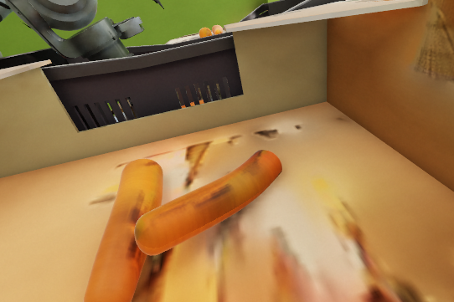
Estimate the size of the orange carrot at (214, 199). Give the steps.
Real size ≈ 13.0 cm
Opposite edges: (136, 243), (281, 162)
Apparent size = sqrt((281 - 136)^2 + (243 - 162)^2) = 166 px
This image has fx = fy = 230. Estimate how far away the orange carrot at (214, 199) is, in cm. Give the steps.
Depth = focal length * real size / apparent size = 230 * 13.0 / 166 = 18.0 cm
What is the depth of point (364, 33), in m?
0.22
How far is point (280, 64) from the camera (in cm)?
29.9
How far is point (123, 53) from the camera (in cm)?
38.6
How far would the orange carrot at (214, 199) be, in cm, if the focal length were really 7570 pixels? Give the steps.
Depth = focal length * real size / apparent size = 7570 * 13.0 / 166 = 592.8 cm
